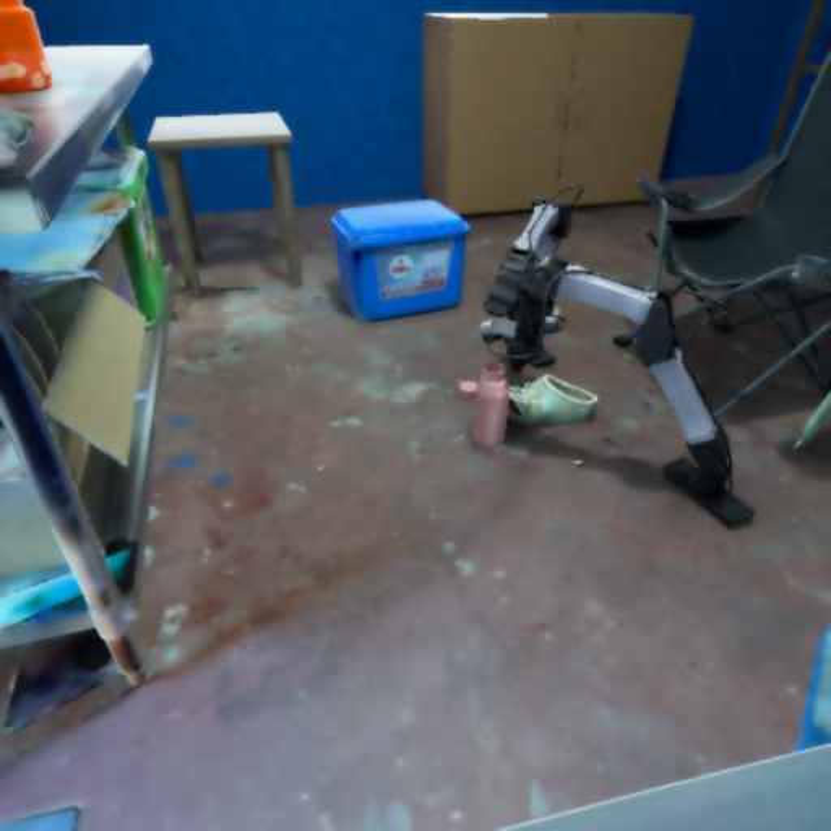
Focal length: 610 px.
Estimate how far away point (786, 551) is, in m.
1.20
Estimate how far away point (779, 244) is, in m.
1.69
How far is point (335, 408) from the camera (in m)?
1.60
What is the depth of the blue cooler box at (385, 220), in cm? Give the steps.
True size: about 37.9 cm
Endpoints: (340, 226), (455, 213)
Size in the image = sqrt((455 - 340)^2 + (226 - 213)^2) = 116 px
Distance = focal length * true size / size in the image = 610 * 37.9 / 116 = 199.3 cm
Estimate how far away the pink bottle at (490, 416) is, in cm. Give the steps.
True size: about 20.5 cm
Endpoints: (488, 447), (494, 363)
Size in the image = sqrt((494 - 488)^2 + (447 - 363)^2) = 84 px
Distance = focal length * true size / size in the image = 610 * 20.5 / 84 = 148.9 cm
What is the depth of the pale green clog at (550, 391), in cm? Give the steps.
True size: about 12.3 cm
Endpoints: (549, 374), (552, 421)
Size in the image = sqrt((552 - 549)^2 + (421 - 374)^2) = 47 px
Distance = focal length * true size / size in the image = 610 * 12.3 / 47 = 159.6 cm
